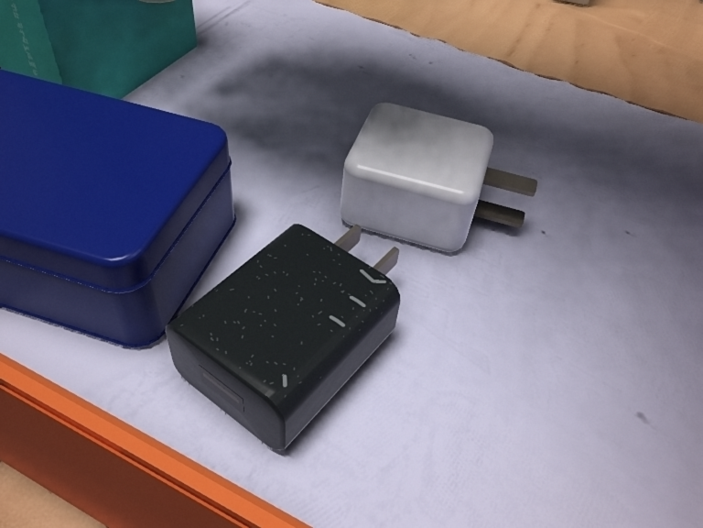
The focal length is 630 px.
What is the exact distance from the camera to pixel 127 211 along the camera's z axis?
0.14 metres

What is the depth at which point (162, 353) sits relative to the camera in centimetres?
15.0

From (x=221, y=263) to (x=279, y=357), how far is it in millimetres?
52

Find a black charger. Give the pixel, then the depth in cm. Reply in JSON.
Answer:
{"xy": [255, 354], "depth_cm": 12.7}

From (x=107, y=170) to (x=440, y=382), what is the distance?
9.3 cm

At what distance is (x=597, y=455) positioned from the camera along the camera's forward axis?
14.1 cm

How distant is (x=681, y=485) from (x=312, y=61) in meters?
0.19

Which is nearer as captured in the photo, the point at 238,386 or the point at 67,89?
the point at 238,386

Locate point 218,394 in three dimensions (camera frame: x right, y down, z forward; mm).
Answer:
(-29, 28, 136)

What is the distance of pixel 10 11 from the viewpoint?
18.0 cm

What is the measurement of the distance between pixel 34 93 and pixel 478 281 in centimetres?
12.8

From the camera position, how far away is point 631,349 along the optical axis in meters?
0.16

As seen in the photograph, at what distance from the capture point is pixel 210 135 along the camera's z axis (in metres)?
0.16

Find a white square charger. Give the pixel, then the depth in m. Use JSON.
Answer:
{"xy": [428, 183], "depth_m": 0.164}

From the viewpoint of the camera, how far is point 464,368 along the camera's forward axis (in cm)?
15.4

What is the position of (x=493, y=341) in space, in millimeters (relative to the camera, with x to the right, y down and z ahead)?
(36, 20, 160)

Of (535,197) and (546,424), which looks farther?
(535,197)

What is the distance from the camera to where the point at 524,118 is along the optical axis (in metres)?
0.23

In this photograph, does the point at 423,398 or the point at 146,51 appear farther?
the point at 146,51
